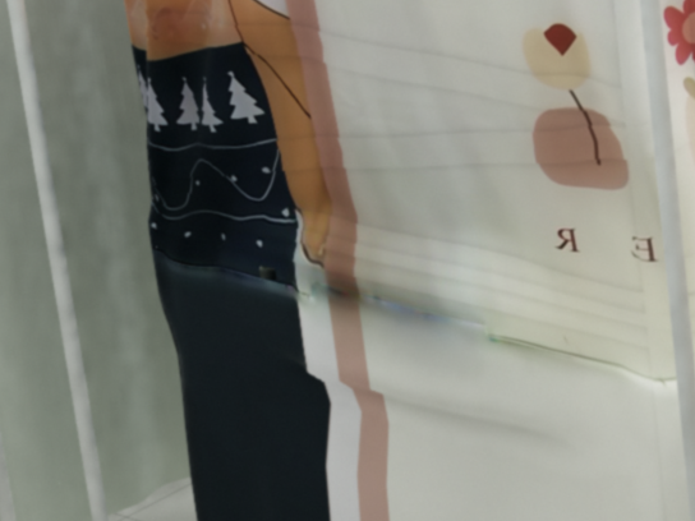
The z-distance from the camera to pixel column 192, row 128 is 438 cm.
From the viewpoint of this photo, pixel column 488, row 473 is 421 cm away.
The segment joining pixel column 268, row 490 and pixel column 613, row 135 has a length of 90 cm.
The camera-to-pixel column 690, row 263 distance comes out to 385 cm.
